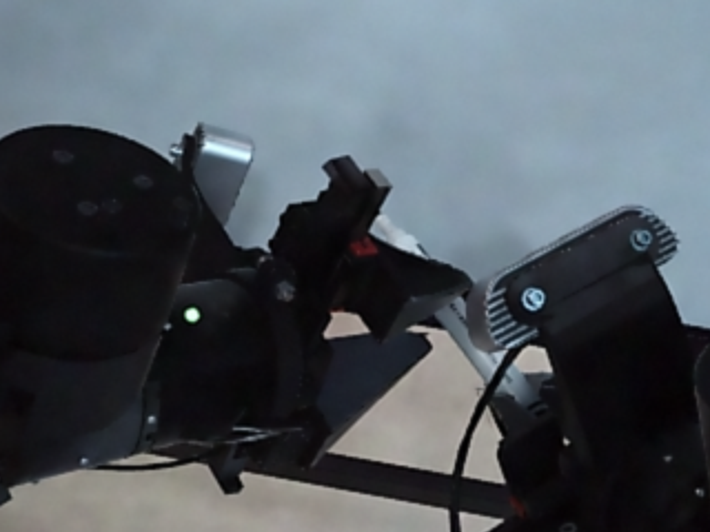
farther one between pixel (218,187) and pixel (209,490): Pixel (209,490)
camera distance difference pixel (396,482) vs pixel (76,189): 70.2 centimeters
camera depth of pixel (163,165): 32.0 centimeters
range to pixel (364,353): 45.5 centimeters
